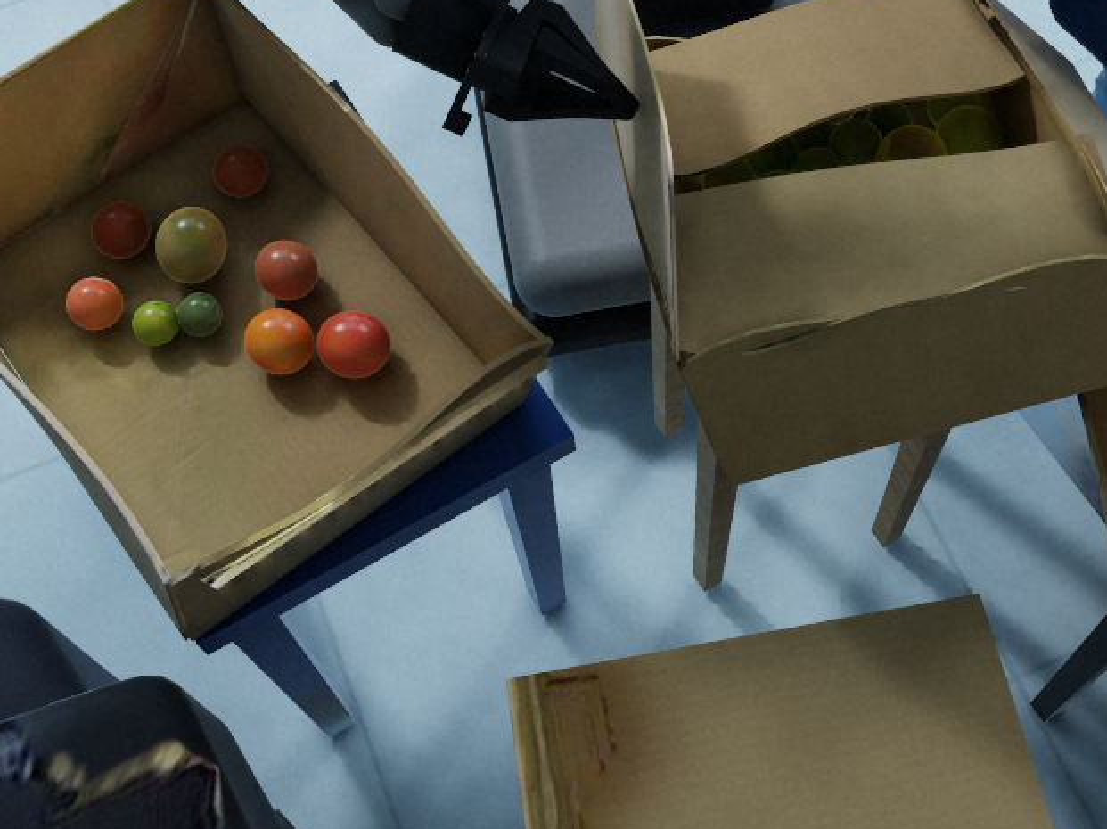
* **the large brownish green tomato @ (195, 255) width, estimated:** 5.1cm
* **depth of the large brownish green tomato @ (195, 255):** 118.6cm
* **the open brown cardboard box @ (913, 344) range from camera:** 95.7cm
